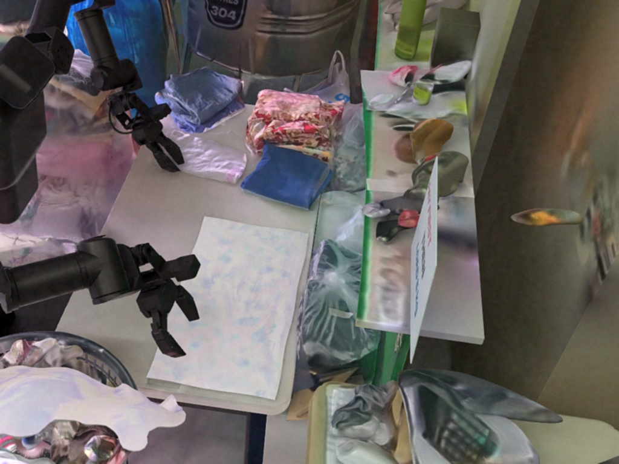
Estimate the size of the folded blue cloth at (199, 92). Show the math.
Actual size ≈ 23.3 cm
Edges: (173, 74), (228, 113)
Size in pixels = sqrt((228 - 173)^2 + (113 - 74)^2) = 67 px
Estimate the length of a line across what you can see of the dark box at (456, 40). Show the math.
Actual size ≈ 11.4 cm
Edges: (433, 36), (475, 45)
Size in pixels = sqrt((475 - 433)^2 + (45 - 36)^2) = 43 px
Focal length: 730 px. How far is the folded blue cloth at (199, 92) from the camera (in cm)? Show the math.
Depth = focal length * actual size / size in pixels = 730 * 23.3 / 67 = 253.9 cm
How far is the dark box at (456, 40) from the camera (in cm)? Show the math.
Depth = focal length * actual size / size in pixels = 730 * 11.4 / 43 = 193.5 cm
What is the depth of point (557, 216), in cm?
138.2
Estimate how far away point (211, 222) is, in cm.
213.7
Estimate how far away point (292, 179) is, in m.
2.258
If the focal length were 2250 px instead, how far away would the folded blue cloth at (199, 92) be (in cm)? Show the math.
Depth = focal length * actual size / size in pixels = 2250 * 23.3 / 67 = 782.5 cm
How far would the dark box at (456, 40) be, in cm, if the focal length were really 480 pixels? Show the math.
Depth = focal length * actual size / size in pixels = 480 * 11.4 / 43 = 127.3 cm
